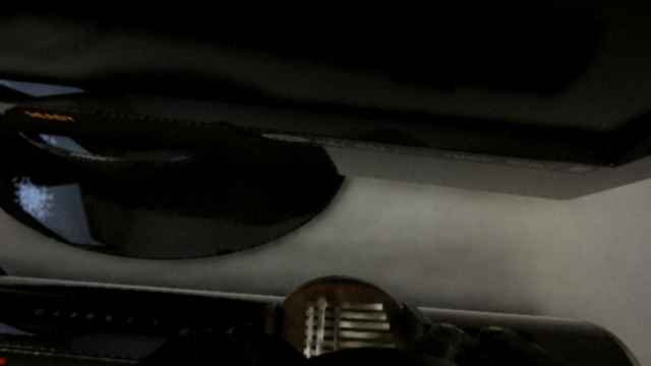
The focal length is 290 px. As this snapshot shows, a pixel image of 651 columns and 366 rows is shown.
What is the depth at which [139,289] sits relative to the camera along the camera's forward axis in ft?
0.762

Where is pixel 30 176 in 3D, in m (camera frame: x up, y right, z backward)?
(0.007, -0.309, -0.307)

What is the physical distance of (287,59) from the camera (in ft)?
0.438

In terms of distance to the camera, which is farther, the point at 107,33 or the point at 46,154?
the point at 46,154

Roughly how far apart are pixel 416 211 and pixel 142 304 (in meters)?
0.240

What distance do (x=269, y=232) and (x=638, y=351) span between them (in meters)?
0.331

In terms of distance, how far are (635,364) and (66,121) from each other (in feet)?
1.351

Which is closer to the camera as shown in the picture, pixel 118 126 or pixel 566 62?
pixel 566 62

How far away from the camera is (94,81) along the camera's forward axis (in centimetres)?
17.8

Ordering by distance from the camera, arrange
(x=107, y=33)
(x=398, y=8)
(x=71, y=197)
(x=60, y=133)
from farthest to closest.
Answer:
(x=71, y=197), (x=60, y=133), (x=107, y=33), (x=398, y=8)

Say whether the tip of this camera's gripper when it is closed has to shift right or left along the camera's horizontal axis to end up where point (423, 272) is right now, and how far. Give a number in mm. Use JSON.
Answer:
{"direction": "right", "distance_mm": 82}

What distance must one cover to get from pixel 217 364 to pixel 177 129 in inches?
5.93

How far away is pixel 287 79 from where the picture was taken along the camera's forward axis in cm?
14.9

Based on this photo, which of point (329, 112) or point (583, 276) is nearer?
point (329, 112)

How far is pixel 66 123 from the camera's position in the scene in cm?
22.1

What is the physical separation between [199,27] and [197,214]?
204mm

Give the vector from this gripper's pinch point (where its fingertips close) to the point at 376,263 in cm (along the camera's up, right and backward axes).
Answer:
(0.5, 3.9, -9.9)

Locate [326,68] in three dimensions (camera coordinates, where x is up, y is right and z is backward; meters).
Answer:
(0.053, 0.000, -0.136)

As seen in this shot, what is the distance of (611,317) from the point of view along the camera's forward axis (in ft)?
0.832

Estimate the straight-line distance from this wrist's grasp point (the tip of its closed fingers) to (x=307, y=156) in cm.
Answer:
11.2

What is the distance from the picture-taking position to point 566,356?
0.599ft

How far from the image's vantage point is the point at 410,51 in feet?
0.388

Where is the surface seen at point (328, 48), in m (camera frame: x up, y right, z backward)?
(0.056, 0.001, -0.123)

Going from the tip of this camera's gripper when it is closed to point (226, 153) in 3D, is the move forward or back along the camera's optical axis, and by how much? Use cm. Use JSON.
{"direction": "forward", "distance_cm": 6.4}

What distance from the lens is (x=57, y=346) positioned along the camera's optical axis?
0.634 ft

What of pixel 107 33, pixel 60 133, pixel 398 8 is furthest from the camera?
pixel 60 133

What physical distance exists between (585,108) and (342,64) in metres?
0.117
